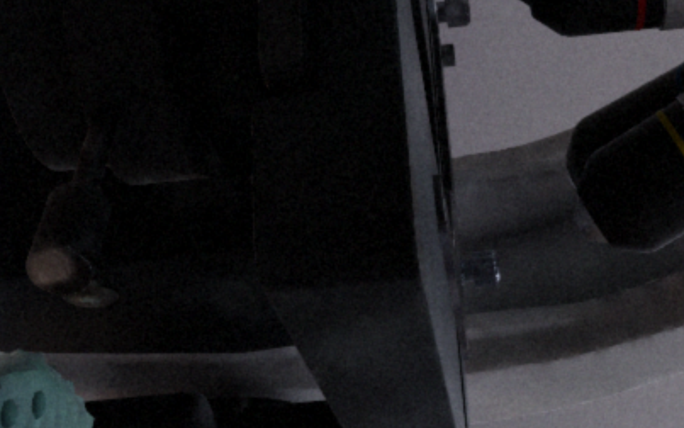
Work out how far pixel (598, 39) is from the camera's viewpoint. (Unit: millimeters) 1130 mm
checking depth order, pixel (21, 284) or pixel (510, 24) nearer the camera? pixel (21, 284)
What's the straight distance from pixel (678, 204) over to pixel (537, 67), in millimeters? 958 mm
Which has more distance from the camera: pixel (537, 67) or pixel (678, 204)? pixel (537, 67)
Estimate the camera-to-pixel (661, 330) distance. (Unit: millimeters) 274 mm
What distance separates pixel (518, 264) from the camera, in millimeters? 329 mm
